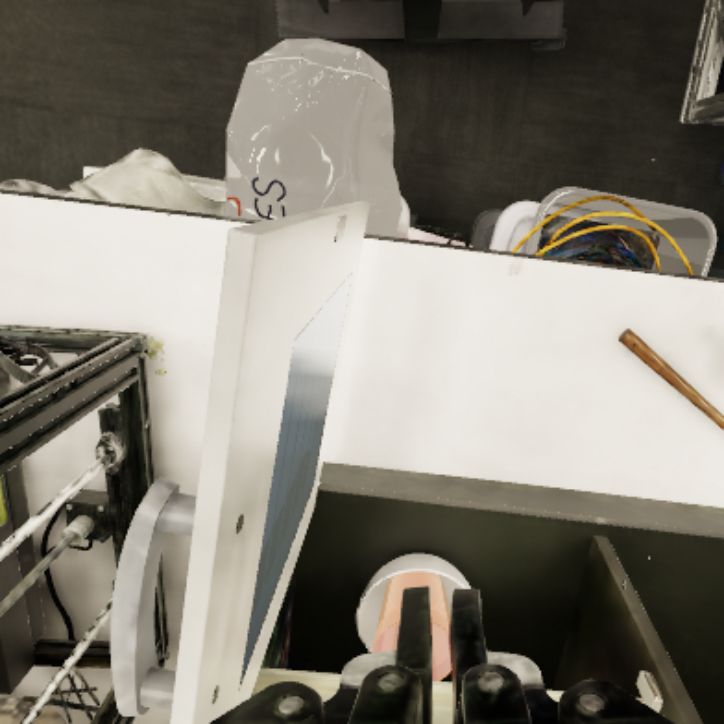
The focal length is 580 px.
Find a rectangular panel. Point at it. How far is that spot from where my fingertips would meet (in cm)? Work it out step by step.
Where the fingertips would meet: pixel (441, 620), depth ~ 15.8 cm
Rectangular panel: pixel (300, 298), depth ~ 23.2 cm
Forward = object depth - fingertip depth = 23.2 - 15.8 = 7.4 cm
Right of the fingertips ~ -5.8 cm
Down from the fingertips ~ -9.8 cm
Straight-line distance = sqrt(forward**2 + right**2 + down**2) = sqrt(7.4**2 + (-5.8)**2 + (-9.8)**2) = 13.6 cm
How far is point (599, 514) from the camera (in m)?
0.605
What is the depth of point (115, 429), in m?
0.566
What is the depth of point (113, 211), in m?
0.537
